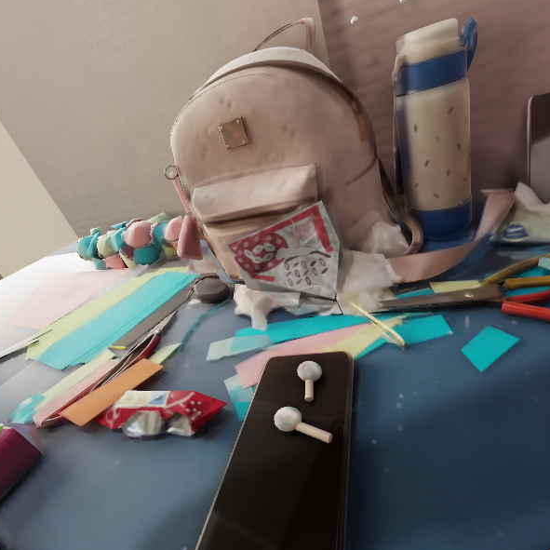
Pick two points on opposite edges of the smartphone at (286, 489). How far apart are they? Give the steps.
Real size ≈ 7.9 cm
Edges: (218, 486), (347, 492)
Apparent size = √((347 − 218)² + (492 − 486)²) = 129 px
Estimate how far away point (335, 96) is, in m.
0.332
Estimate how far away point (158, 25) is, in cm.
48.3
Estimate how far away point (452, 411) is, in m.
0.210
